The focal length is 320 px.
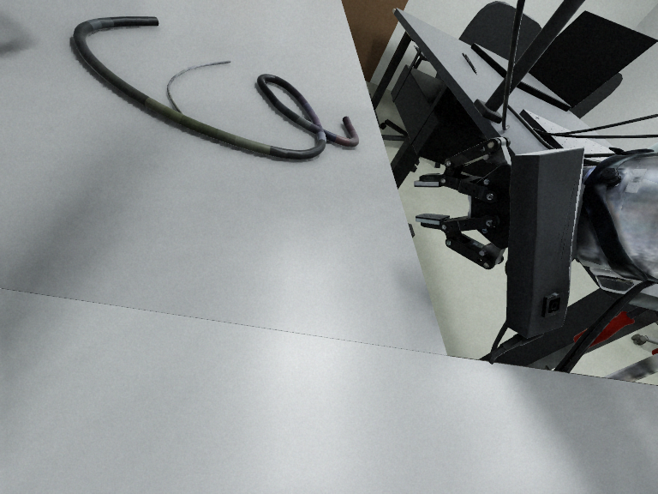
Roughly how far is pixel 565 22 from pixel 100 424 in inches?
26.56

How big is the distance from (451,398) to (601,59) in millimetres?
1282

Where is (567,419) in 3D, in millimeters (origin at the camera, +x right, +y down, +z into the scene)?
(170, 123, 228)

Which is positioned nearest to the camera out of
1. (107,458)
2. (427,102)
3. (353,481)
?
(107,458)

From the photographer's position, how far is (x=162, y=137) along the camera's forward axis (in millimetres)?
254

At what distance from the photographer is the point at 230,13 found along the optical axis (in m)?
0.51

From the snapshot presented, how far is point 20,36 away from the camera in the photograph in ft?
0.88

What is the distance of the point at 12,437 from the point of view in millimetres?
117

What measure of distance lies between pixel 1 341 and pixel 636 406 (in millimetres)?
425

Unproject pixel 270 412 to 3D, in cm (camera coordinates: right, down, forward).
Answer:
(-2.9, 8.1, 15.6)

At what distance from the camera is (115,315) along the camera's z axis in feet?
0.52

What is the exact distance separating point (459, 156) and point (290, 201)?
186 millimetres

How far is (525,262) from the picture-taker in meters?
0.22

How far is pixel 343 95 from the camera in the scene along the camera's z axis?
464 millimetres

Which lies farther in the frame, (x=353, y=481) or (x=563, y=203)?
(x=563, y=203)

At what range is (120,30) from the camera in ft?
1.11

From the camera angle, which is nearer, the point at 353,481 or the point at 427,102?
the point at 353,481
